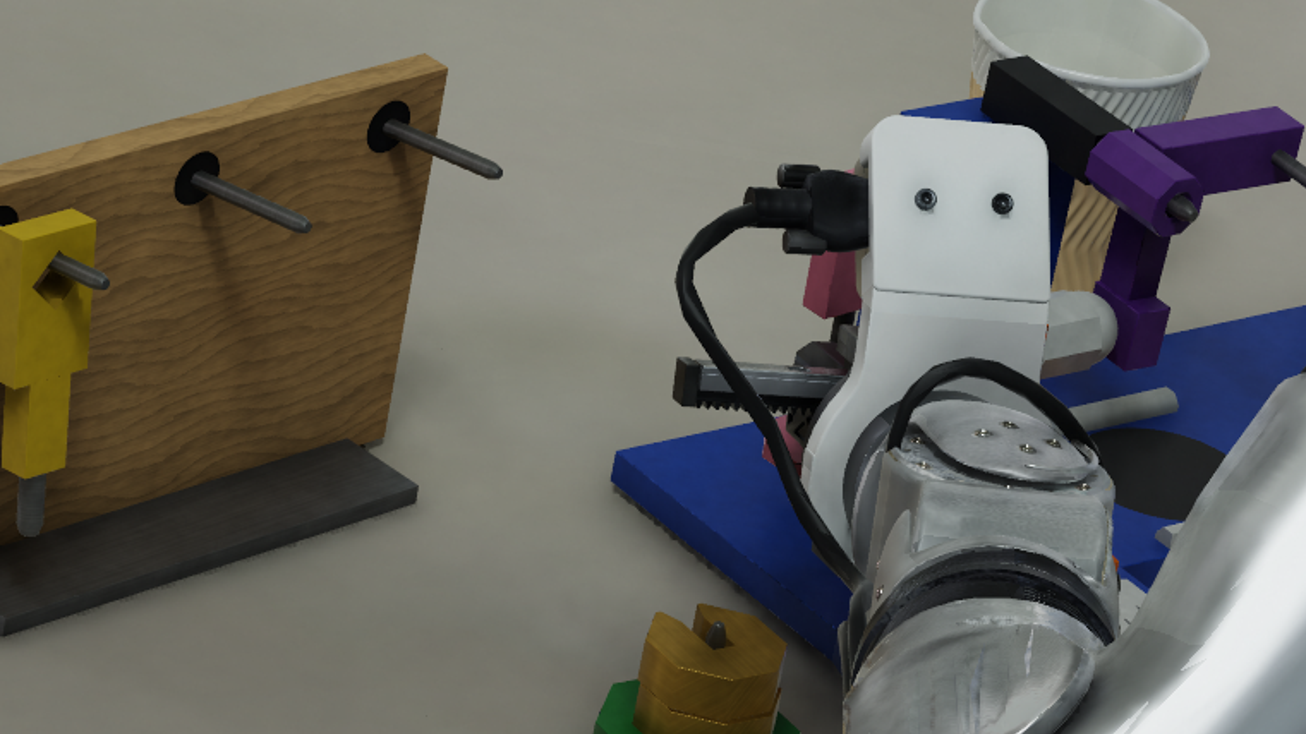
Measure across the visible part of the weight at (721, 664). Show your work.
Physical size ≈ 3.7 cm
Edge pixels: (643, 645), (780, 679)
Size in the image = √((780 − 643)² + (679 − 645)²) = 141 px
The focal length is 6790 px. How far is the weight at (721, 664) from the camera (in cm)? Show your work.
Distance from the camera = focal length × physical size / size in the image = 6790 × 3.7 / 141 = 178.2 cm
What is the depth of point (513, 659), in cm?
183.5
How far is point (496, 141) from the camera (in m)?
2.113
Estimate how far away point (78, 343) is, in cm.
176.8
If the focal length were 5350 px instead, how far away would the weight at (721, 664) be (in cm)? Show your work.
Distance from the camera = focal length × physical size / size in the image = 5350 × 3.7 / 141 = 140.4 cm
